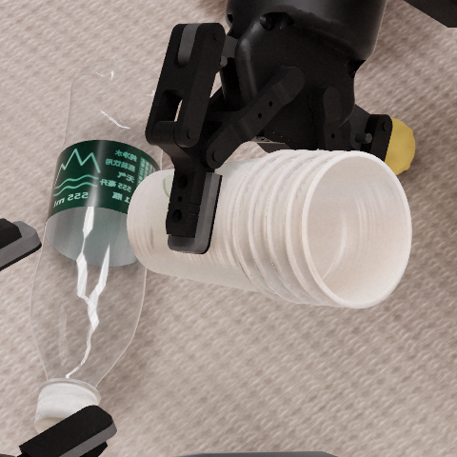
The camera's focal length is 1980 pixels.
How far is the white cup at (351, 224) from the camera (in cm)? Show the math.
True span ≈ 7.0 cm
Opposite edges: (351, 151), (351, 308)
Span in pixels = 308 - 151 = 157 px
Depth = focal length × true span / span in pixels = 1980 × 7.0 / 157 = 88.3 cm
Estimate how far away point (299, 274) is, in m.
0.881
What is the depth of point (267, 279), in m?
0.899
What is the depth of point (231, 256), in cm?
91.0
